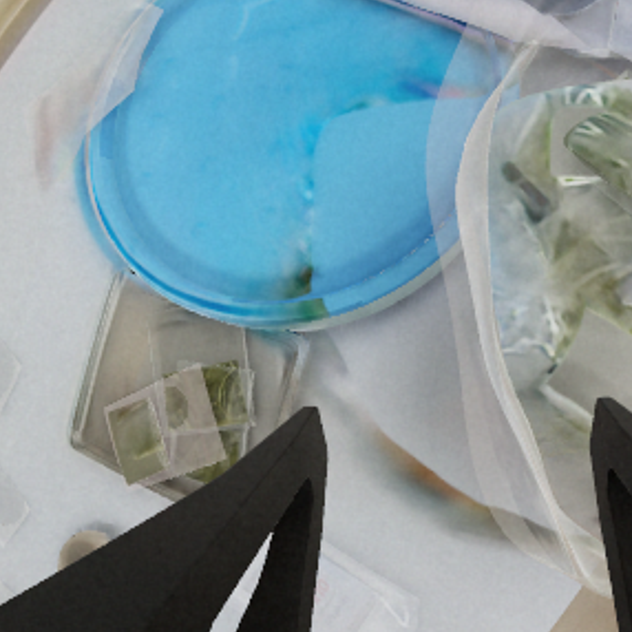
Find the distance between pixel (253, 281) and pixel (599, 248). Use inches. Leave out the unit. 9.3
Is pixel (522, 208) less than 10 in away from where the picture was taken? Yes
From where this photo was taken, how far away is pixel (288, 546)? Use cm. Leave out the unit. 10.2
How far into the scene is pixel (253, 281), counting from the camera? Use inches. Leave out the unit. 15.2
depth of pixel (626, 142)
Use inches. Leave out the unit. 8.0
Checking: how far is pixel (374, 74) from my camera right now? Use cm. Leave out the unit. 38.3
